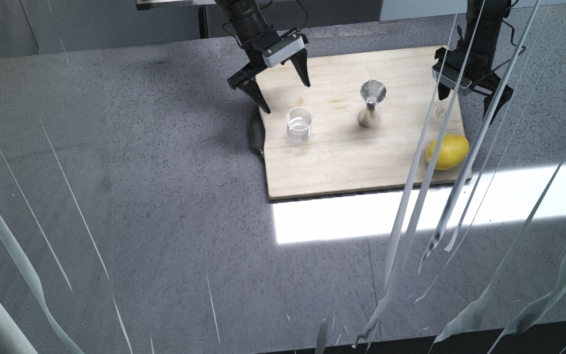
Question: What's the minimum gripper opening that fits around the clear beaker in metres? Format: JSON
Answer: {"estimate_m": 0.05}

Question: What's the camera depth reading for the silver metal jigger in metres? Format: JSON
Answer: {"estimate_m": 2.27}

